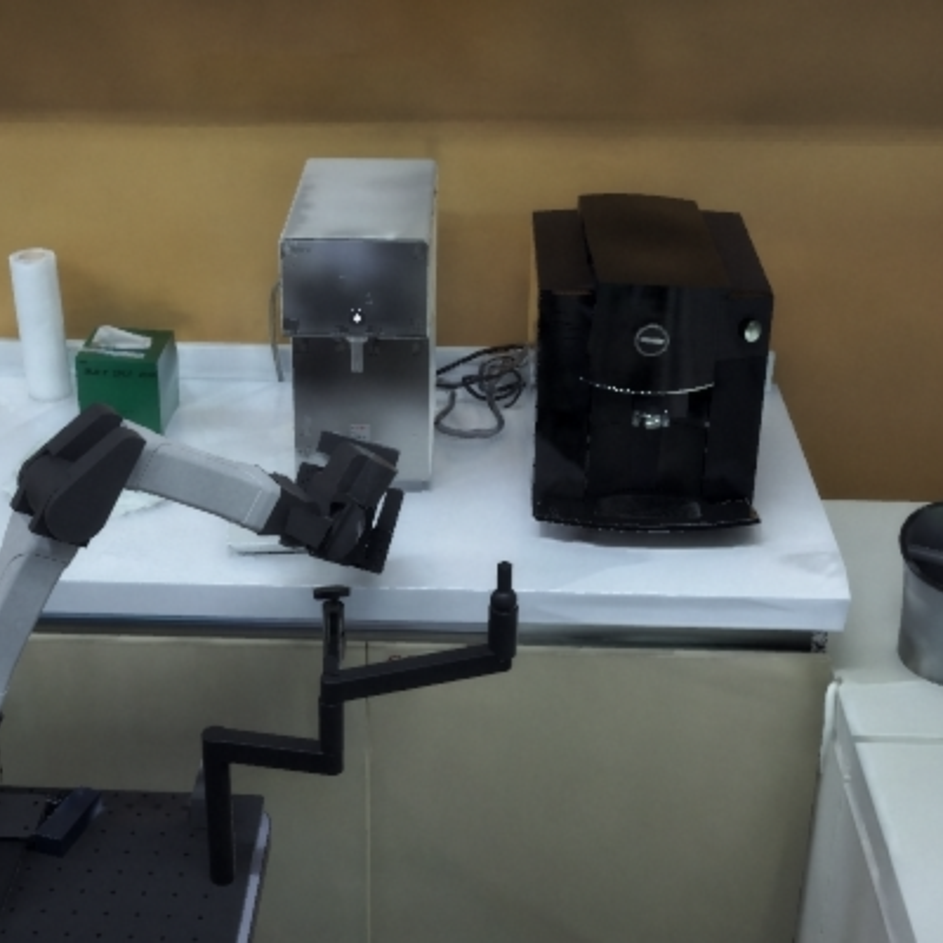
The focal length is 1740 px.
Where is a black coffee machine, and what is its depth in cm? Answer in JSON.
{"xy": [607, 442], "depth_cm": 218.8}
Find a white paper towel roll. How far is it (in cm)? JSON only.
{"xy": [27, 267], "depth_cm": 244.1}
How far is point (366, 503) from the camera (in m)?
1.879
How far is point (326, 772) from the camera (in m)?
1.635
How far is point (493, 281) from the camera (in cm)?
256.6
